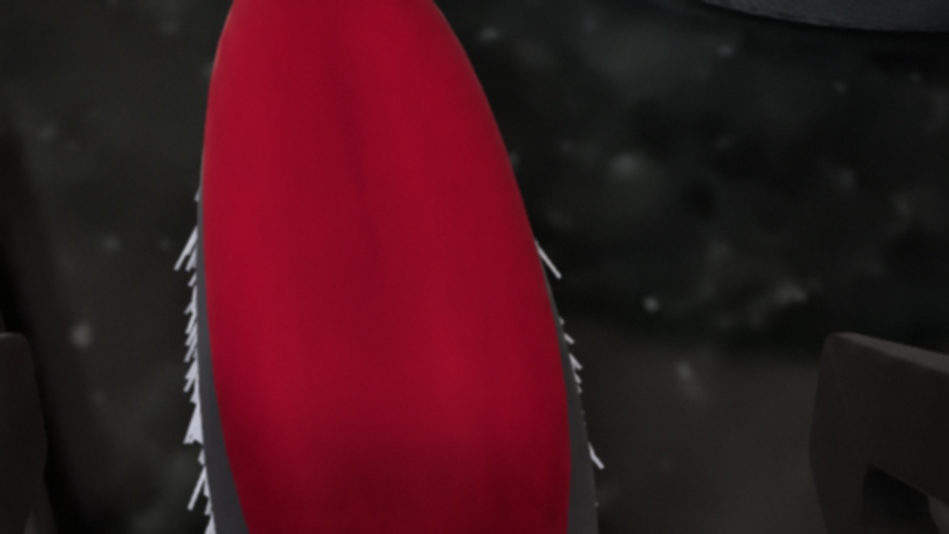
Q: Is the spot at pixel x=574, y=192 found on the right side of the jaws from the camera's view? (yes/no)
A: Yes.
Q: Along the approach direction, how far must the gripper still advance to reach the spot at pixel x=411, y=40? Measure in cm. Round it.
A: 5
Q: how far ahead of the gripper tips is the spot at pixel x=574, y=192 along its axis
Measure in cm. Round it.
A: 10
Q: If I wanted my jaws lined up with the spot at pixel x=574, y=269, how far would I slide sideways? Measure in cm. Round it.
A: right 2
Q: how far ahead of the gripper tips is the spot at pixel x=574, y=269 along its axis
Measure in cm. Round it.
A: 8
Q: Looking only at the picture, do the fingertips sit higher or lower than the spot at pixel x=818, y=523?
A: Higher.
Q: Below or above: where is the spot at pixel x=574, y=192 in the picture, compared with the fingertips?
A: Above.
